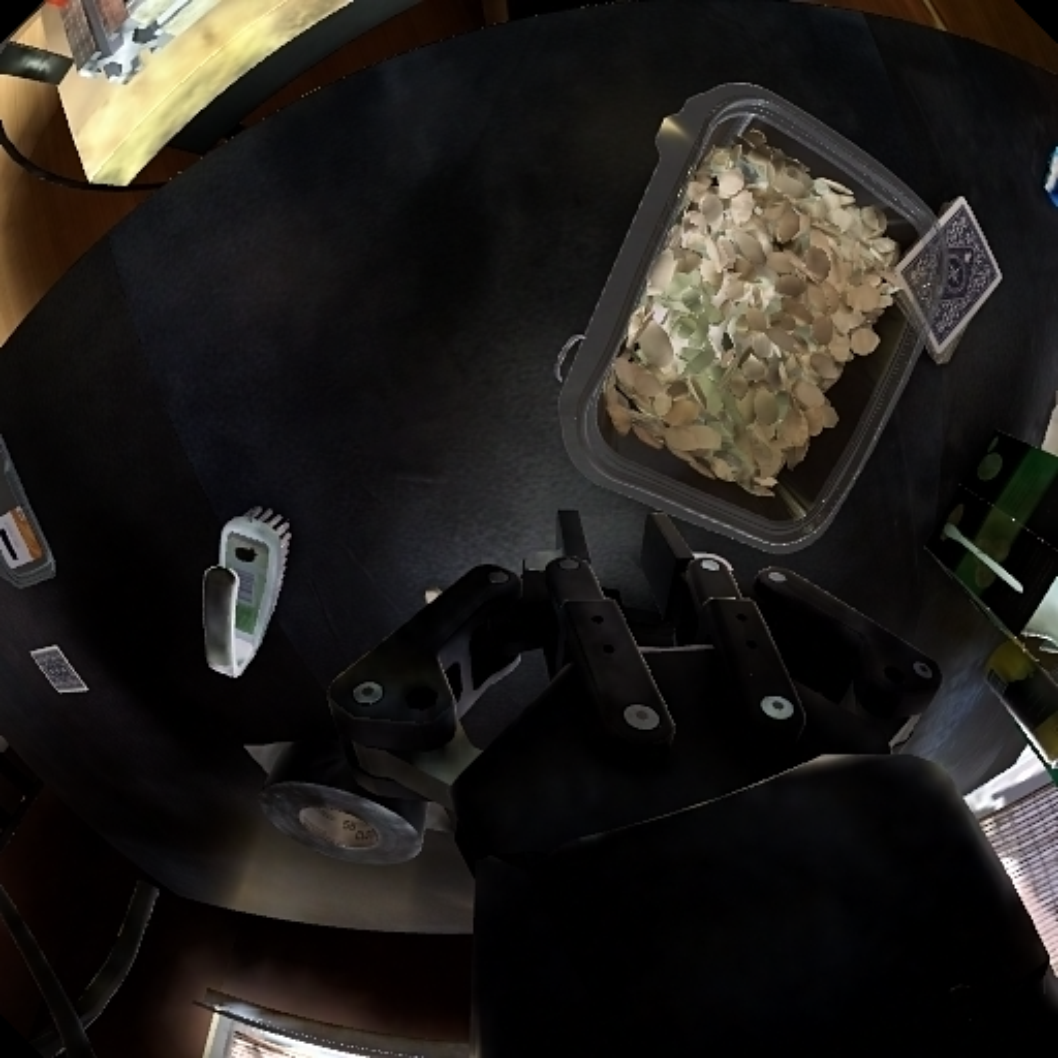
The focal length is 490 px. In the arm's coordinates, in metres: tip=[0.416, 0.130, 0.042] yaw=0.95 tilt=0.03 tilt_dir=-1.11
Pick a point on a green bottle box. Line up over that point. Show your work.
Green bottle box: at (1021, 546)
Spot straight below the gripper: (582, 448)
Offset right in the picture ≈ 0.281 m
Offset up in the picture ≈ -0.010 m
Picture right, in the arm's axes = (cos(yaw), sin(yaw)) = (cos(0.95), sin(0.95)) = (0.582, 0.813)
Picture up, in the arm's axes = (-sin(yaw), cos(yaw)) = (-0.813, 0.582)
Move = offset right × picture right + offset up × picture up = 0.281 × (0.582, 0.813) + (-0.010) × (-0.813, 0.582) = (0.172, 0.223) m
Goal = tip + move = (0.416, 0.130) + (0.172, 0.223) = (0.588, 0.353) m
Length of the move = √(0.172² + 0.223²) = 0.282 m
Lined up before the move (within 0.02 m)? 0.282 ≥ 0.02, so no
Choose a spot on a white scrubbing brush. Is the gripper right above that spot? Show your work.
White scrubbing brush: at (253, 565)
Spot straight below the gripper: (582, 448)
Offset right in the picture ≈ -0.190 m
Offset up in the picture ≈ -0.066 m
Picture right, in the arm's axes = (cos(yaw), sin(yaw)) = (cos(0.95), sin(0.95)) = (0.582, 0.813)
Picture up, in the arm's axes = (-sin(yaw), cos(yaw)) = (-0.813, 0.582)
Move = offset right × picture right + offset up × picture up = -0.190 × (0.582, 0.813) + (-0.066) × (-0.813, 0.582) = (-0.057, -0.193) m
Goal = tip + move = (0.416, 0.130) + (-0.057, -0.193) = (0.359, -0.063) m
Length of the move = √((-0.057)² + (-0.193)²) = 0.201 m
Lined up (within 0.02 m)? 0.201 ≥ 0.02, so no
